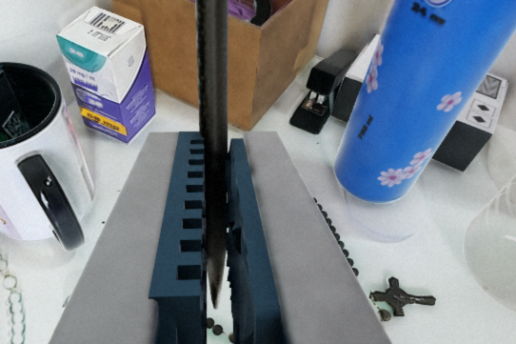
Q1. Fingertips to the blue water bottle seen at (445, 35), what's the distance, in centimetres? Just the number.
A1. 21.8

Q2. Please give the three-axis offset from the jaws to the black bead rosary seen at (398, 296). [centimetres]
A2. 13.4 right, then 16.9 down, then 16.1 forward

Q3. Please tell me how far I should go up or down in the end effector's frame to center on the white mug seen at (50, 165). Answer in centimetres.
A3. 7.1 down

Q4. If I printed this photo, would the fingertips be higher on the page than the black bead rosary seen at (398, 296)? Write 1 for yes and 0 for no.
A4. 1

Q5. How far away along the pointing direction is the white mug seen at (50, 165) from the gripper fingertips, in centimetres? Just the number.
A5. 18.8

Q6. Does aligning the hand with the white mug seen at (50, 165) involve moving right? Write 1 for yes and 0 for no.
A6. 0

